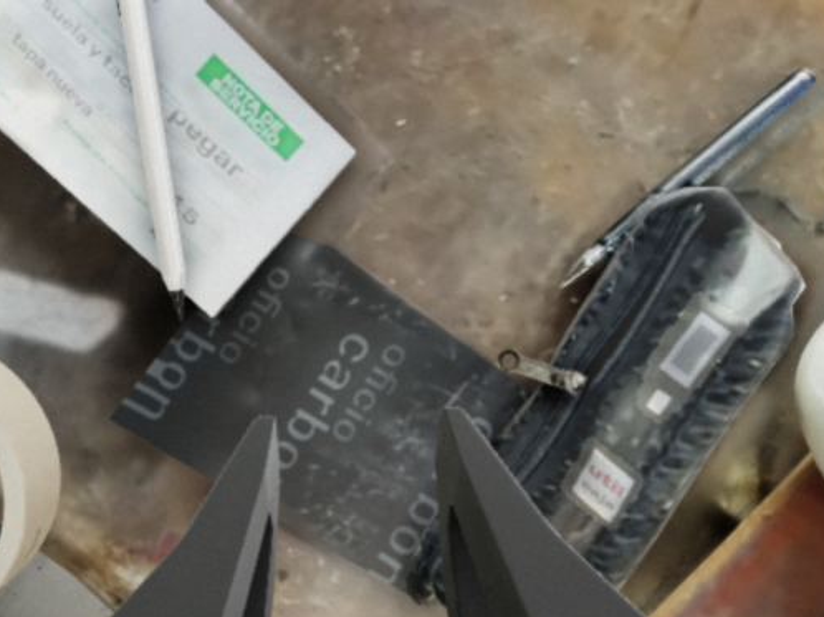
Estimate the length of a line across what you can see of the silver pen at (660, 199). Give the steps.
True span ≈ 13.2 cm
Edge pixels: (557, 286), (812, 72)
Span in the image = √((812 − 557)² + (286 − 72)²) = 333 px
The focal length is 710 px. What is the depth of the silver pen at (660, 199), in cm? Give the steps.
Distance from the camera = focal length × true span / span in the image = 710 × 13.2 / 333 = 28.1 cm
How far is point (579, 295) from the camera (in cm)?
30.7
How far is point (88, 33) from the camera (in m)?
0.282
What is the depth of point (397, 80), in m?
0.297
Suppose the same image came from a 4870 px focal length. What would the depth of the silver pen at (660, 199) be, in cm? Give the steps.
Distance from the camera = focal length × true span / span in the image = 4870 × 13.2 / 333 = 193.0 cm
